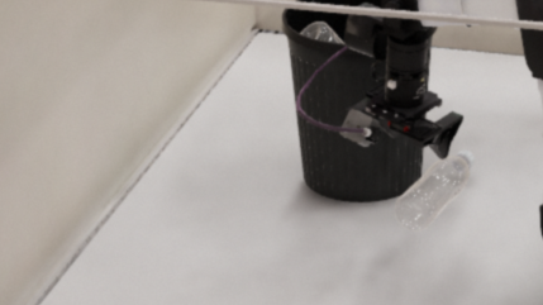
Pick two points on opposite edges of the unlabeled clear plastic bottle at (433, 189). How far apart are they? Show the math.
Real size ~ 5.8 cm
Endpoints: (420, 177), (448, 204)
Size in the image = sqrt((448 - 420)**2 + (204 - 177)**2) = 39 px
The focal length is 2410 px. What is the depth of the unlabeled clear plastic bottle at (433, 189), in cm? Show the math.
Depth = focal length * real size / size in the image = 2410 * 5.8 / 39 = 358.4 cm
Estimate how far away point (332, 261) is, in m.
3.535
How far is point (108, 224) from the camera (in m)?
3.643
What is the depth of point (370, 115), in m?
3.506
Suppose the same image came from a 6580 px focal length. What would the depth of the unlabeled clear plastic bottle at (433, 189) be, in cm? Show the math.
Depth = focal length * real size / size in the image = 6580 * 5.8 / 39 = 978.6 cm
